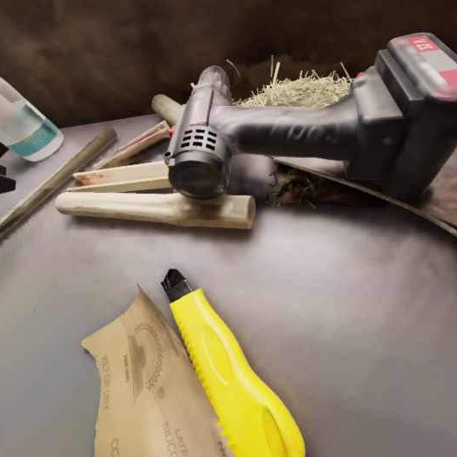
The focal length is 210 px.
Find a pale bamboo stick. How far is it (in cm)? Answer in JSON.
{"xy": [234, 207], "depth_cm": 19.2}
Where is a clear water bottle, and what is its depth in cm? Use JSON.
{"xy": [15, 116], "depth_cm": 36.0}
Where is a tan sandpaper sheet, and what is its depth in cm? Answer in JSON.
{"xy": [155, 402], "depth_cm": 15.1}
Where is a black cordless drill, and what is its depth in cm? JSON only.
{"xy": [436, 105], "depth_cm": 11.3}
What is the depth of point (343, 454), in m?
0.117
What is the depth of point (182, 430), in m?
0.135
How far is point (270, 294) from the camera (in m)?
0.172
